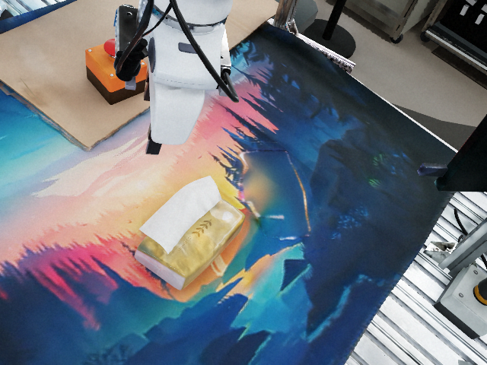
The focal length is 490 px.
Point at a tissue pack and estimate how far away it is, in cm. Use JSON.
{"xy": [172, 241], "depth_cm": 64.1}
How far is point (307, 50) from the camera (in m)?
1.03
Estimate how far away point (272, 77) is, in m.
0.97
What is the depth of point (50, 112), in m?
0.79
